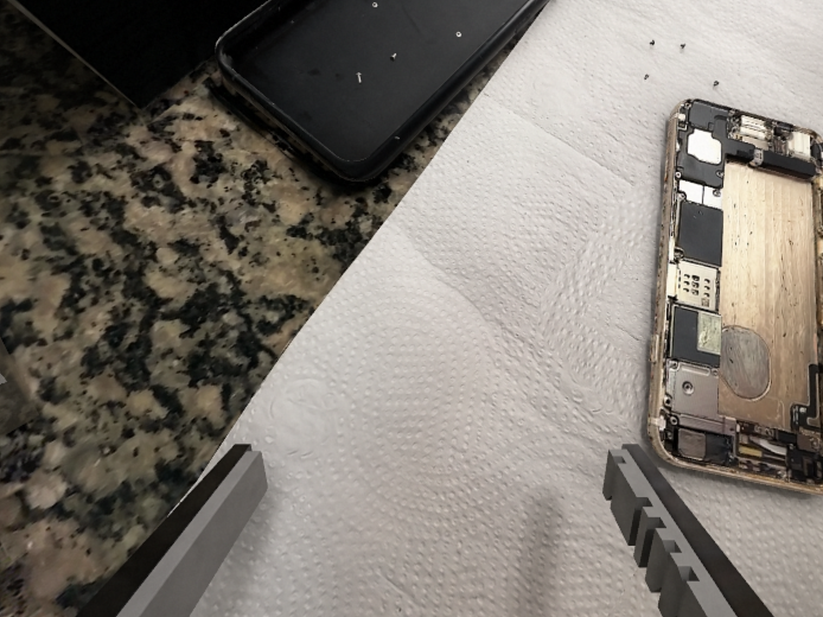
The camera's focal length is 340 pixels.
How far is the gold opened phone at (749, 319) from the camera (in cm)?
12.8
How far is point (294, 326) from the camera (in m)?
0.109
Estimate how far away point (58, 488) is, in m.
0.094
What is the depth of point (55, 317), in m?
0.103
